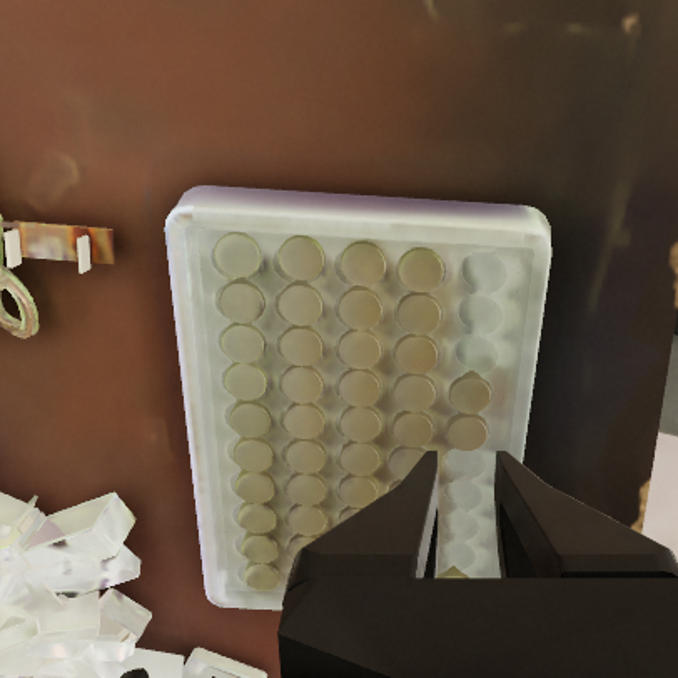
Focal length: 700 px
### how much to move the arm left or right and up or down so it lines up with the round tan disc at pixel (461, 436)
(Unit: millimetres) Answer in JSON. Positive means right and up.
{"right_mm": -1, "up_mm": 4}

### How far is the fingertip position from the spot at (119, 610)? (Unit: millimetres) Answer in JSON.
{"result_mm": 135}

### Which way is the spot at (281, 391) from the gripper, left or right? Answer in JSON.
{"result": "left"}

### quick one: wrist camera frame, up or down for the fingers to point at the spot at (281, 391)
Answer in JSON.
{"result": "up"}

